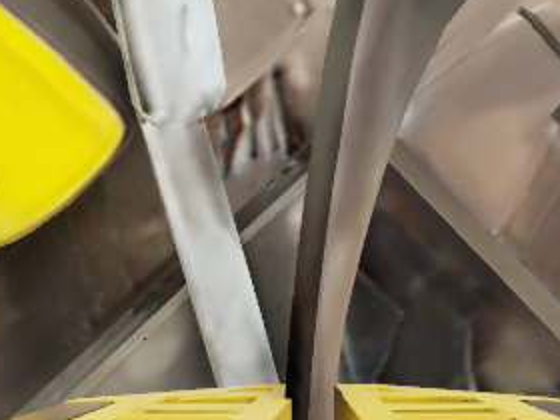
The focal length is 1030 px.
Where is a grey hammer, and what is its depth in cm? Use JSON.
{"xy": [155, 41], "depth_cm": 23.1}
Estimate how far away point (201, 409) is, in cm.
11.1
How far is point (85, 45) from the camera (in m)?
0.246
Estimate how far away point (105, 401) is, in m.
0.117
